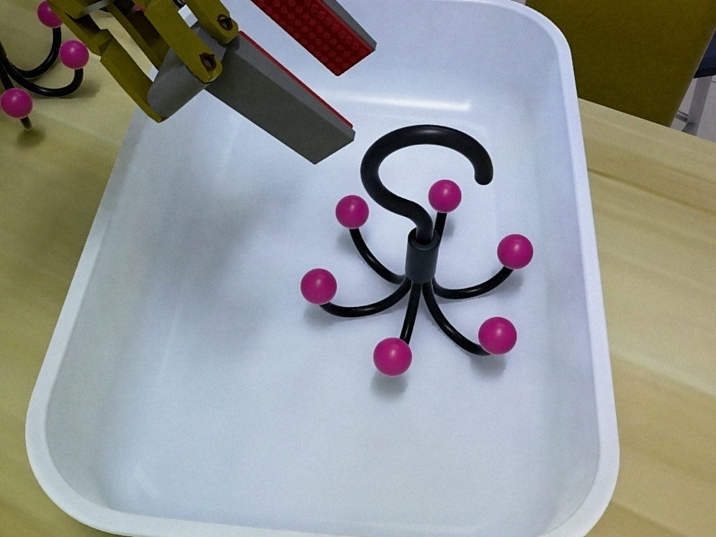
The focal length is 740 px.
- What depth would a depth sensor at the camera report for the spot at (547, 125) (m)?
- About 0.449 m
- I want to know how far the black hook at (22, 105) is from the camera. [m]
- About 0.473 m
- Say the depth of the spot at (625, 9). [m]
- About 0.545 m
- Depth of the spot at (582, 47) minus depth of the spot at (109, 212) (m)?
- About 0.214 m
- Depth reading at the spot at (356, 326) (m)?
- About 0.420 m
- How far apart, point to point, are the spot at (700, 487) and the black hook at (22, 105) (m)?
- About 0.453 m
